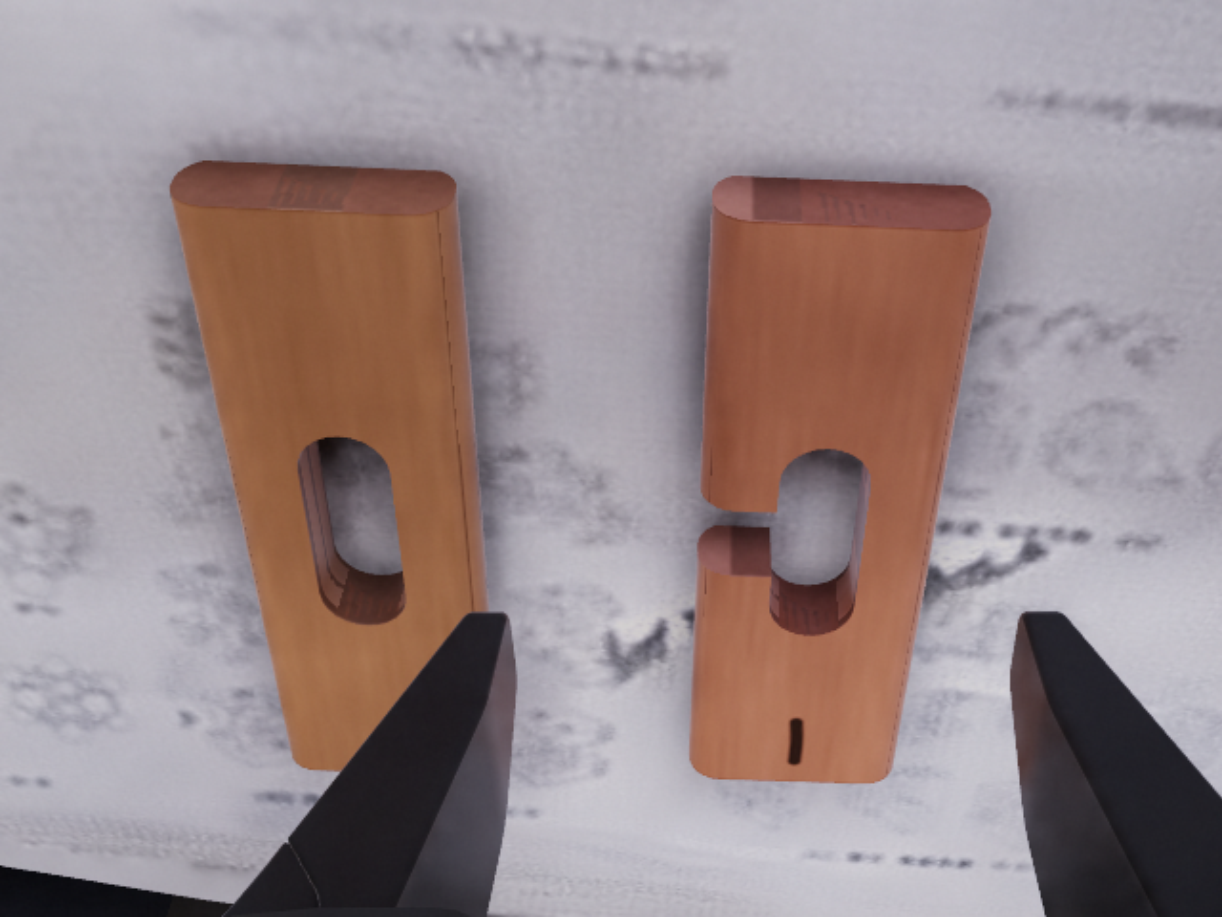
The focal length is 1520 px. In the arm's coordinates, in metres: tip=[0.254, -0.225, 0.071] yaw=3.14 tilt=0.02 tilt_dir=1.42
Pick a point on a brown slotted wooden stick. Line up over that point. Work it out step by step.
Brown slotted wooden stick: pixel (325, 270)
Going straight down, the gripper lands at: (760, 469)
Gap right in the image ~ -0.045 m
Gap up in the image ~ 0.027 m
Image right, in the arm's axes = (cos(yaw), sin(yaw)) = (cos(3.14), sin(3.14)) = (-1.000, 0.002)
Image up, in the arm's axes = (-sin(yaw), cos(yaw)) = (-0.002, -1.000)
Move = gap right * image right + gap up * image up = -0.045 * (-1.000, 0.002) + 0.027 * (-0.002, -1.000) = (0.045, -0.027) m
Target = tip + move = (0.254, -0.225) + (0.045, -0.027) = (0.299, -0.252) m
Length of the move = sqrt(0.045**2 + (-0.027)**2) = 0.052 m
Lined up already (within 0.02 m)? 0.052 >= 0.02, so no
